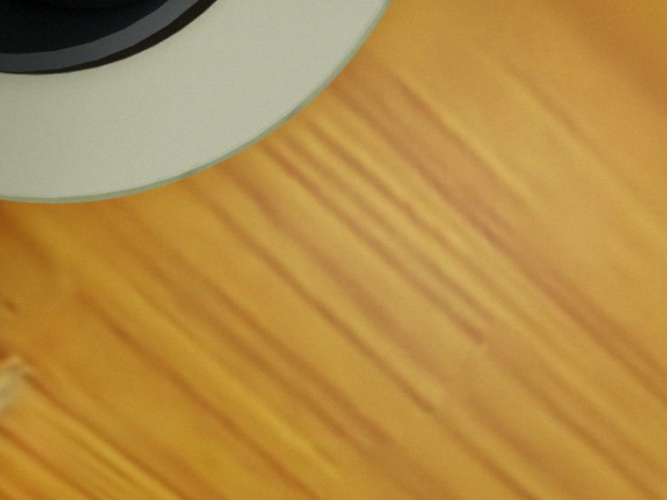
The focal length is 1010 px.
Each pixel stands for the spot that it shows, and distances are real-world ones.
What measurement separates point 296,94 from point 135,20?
2.4 centimetres

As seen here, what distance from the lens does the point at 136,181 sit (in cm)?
14.5

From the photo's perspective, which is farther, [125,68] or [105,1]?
[105,1]

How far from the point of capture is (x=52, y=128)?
14.2cm

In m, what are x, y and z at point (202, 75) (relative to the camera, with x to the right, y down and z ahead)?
(-0.018, -0.024, 0.140)

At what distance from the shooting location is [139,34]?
13.3 cm

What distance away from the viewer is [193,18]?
0.456ft

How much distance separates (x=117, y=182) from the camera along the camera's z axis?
0.476 ft

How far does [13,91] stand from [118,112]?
0.015m

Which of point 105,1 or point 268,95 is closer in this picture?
point 268,95

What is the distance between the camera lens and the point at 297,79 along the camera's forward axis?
5.52 inches

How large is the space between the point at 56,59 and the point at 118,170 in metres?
0.018

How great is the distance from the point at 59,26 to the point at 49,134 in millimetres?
23

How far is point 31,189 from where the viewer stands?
14.5 cm

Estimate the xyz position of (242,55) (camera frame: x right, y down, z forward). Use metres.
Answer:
(-0.013, -0.027, 0.139)

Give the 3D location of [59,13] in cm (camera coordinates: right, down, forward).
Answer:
(-4.6, -3.9, 16.8)

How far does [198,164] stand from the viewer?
0.145 metres

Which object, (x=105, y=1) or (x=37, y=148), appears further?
(x=105, y=1)

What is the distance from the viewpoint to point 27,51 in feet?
0.444
